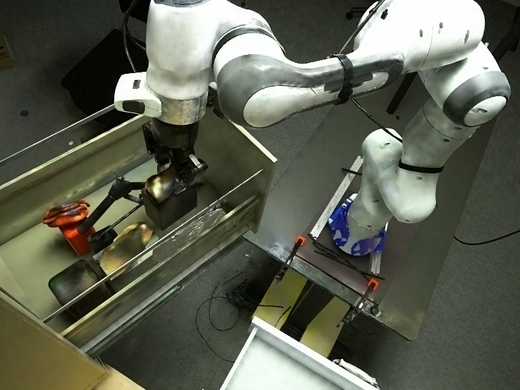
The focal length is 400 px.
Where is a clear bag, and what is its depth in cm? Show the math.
Pixel: (185, 234)
Edges: (153, 258), (222, 209)
Size in pixels = sqrt((222 - 153)^2 + (258 - 209)^2) = 85 px
True size: about 15.6 cm
Depth = focal length * true size / size in pixels = 400 * 15.6 / 85 = 73.4 cm
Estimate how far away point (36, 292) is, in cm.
84.8
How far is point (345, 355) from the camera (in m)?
1.780
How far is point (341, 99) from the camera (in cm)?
53.4
